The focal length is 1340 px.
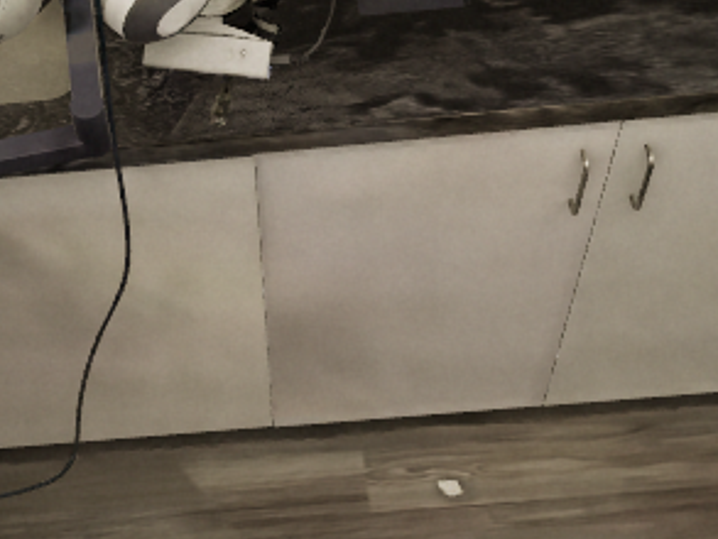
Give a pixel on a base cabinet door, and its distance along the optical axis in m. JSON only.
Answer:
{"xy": [410, 302], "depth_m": 1.989}

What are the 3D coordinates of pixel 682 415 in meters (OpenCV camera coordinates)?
(0.558, 0.255, 2.414)

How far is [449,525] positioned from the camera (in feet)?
7.48

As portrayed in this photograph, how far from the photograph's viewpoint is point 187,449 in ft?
7.70

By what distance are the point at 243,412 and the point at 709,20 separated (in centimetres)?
94.9

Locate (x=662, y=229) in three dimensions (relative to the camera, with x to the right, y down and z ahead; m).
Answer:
(0.412, -0.054, 1.907)

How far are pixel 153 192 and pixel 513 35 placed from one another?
49.3 centimetres

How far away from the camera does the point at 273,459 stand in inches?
92.21

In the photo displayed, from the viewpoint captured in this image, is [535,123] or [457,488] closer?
[535,123]

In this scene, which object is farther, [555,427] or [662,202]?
[555,427]

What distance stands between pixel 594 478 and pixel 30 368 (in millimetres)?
977

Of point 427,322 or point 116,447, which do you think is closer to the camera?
point 427,322

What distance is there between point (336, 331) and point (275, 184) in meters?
0.38

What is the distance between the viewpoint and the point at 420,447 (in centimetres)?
236.4

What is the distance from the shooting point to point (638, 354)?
218.6 centimetres

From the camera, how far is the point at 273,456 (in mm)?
2345

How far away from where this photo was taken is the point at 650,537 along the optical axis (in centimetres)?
228.0

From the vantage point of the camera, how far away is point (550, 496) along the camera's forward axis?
91.24 inches
